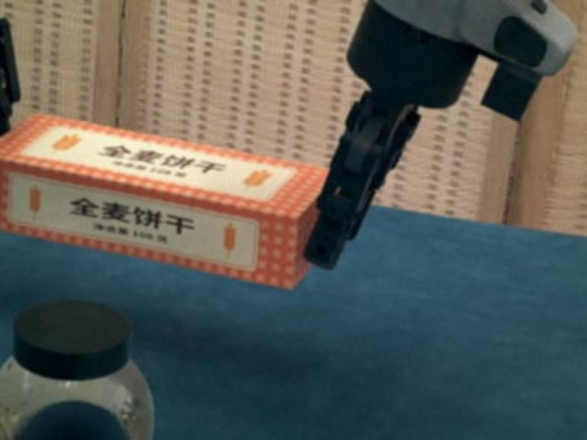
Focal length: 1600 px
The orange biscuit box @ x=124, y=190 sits 1.021 m from the camera.
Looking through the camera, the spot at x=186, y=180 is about 1.026 m away.
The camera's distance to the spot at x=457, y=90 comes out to 0.966 m.
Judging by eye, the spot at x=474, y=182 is 1.677 m from the camera.
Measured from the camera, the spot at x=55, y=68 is 1.886 m away.
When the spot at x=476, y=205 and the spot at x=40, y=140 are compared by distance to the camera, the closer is the spot at x=40, y=140.
